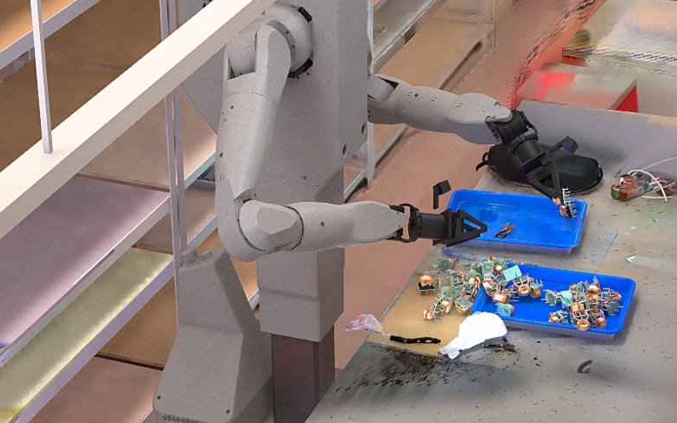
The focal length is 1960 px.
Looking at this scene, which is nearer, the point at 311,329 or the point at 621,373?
the point at 621,373

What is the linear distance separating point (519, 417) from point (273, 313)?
87.3 cm

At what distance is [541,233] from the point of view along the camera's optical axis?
15.249 ft

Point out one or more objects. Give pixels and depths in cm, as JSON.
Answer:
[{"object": "white cloth", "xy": [477, 325], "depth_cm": 422.7}]

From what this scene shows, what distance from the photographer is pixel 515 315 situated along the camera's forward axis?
4.30 m

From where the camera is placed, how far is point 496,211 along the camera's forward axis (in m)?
4.75

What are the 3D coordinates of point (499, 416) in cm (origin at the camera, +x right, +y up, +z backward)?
(32.2, -41.1, -394.9)

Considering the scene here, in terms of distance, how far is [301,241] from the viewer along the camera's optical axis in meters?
4.04

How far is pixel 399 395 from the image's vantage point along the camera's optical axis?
402.2cm

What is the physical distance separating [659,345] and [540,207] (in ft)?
2.20

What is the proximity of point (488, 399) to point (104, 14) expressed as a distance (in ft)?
6.09

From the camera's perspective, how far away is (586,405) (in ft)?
13.07

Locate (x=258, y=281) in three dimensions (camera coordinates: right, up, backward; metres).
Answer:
(-0.188, -0.164, -4.595)

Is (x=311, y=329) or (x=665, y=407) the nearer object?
(x=665, y=407)

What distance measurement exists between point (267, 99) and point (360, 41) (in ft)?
1.28

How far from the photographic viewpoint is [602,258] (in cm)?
454.1

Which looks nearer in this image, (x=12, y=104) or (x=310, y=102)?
(x=310, y=102)

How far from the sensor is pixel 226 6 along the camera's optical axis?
2659 millimetres
